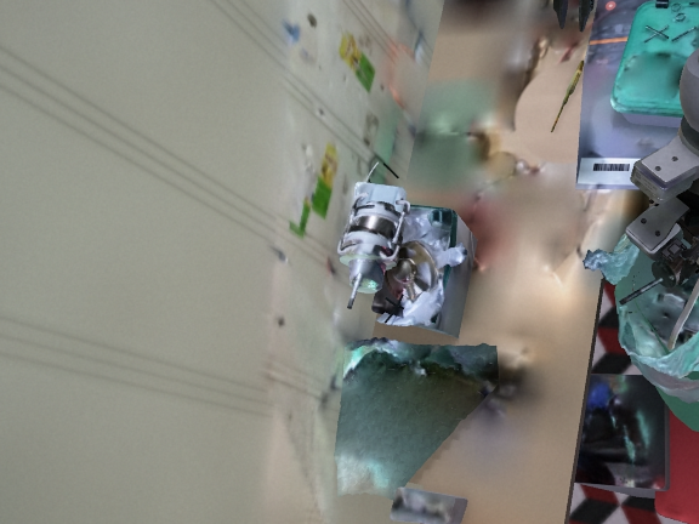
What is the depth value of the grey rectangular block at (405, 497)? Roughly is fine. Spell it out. Forty-three inches
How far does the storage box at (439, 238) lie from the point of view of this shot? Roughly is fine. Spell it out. Forty-four inches
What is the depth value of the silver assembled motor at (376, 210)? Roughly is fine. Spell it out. Forty-two inches
